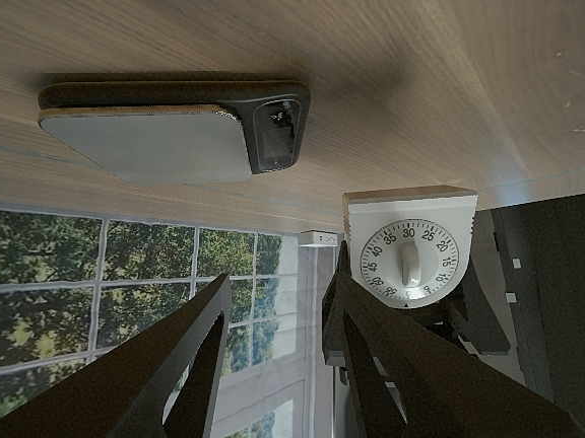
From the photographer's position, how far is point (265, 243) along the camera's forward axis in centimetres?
87.0

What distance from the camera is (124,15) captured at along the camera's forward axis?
147 millimetres

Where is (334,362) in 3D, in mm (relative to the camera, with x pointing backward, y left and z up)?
(-202, -31, -105)

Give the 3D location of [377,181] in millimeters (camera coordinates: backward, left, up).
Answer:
(-449, -137, 61)

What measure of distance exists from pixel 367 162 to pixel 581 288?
1672 mm

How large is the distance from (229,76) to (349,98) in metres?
0.100

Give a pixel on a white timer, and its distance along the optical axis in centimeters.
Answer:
[404, 231], 18.0 centimeters

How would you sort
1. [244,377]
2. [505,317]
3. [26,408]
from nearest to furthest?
1. [26,408]
2. [244,377]
3. [505,317]

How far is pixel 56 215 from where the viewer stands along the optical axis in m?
0.505

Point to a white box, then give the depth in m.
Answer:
(320,237), 0.919 m

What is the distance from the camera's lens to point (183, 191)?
1.458 ft

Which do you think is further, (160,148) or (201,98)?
(160,148)

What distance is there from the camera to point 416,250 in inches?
6.98

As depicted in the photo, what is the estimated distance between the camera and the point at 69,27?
15.1cm

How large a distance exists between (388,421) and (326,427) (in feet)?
3.906

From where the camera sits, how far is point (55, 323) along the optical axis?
48.7 cm

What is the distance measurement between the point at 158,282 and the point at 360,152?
1.747 ft

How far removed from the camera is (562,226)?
4.685 ft

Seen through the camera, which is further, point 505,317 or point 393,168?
point 505,317
